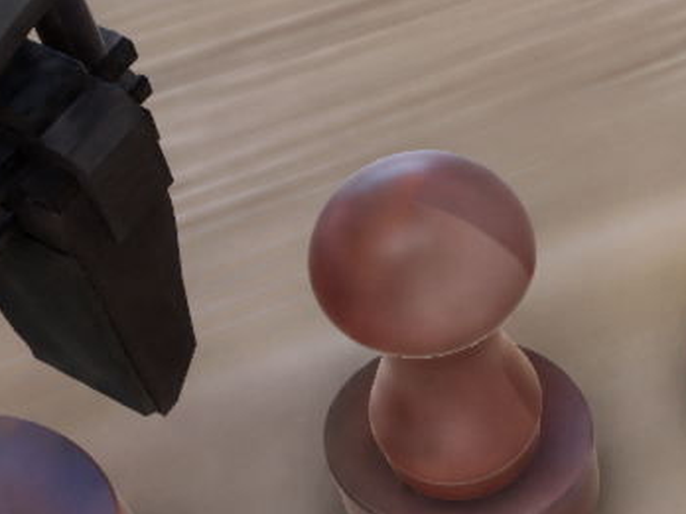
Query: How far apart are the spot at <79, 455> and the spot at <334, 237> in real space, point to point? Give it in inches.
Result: 2.1
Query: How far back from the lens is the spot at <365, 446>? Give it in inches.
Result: 9.7
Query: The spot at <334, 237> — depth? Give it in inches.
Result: 7.9
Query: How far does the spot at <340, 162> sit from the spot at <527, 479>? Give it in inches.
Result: 3.3
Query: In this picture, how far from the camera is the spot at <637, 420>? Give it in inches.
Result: 10.2
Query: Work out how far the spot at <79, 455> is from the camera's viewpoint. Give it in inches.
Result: 9.0
